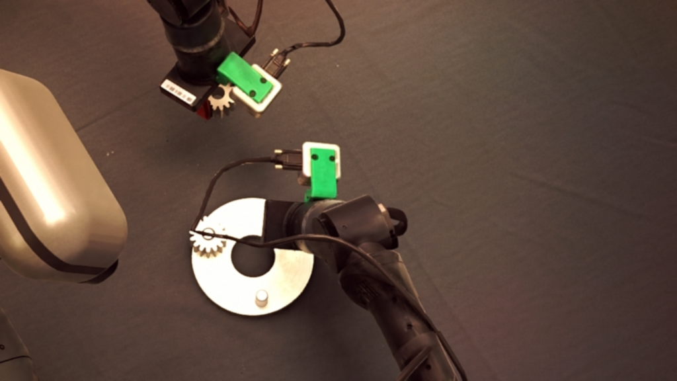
In this image, the depth of the silver carrier plate at (221, 279) is roughly 205 cm.
The planetary gear at (216, 243) and the silver carrier plate at (221, 279) sit about 4 cm from each other.
Seen from the camera, the planetary gear at (216, 243) lies at a depth of 204 cm.
In this photo, of the point at (23, 186) and the point at (118, 183), the one closer to the camera is the point at (23, 186).
The distance from the camera to the point at (471, 362) comes out to 205 cm.
distance from the point at (471, 362) to the point at (365, 77) is roughly 36 cm
The vector from the point at (656, 369) to the point at (23, 186) has a length of 92 cm.
The camera is separated from the point at (656, 369) by 206 cm.
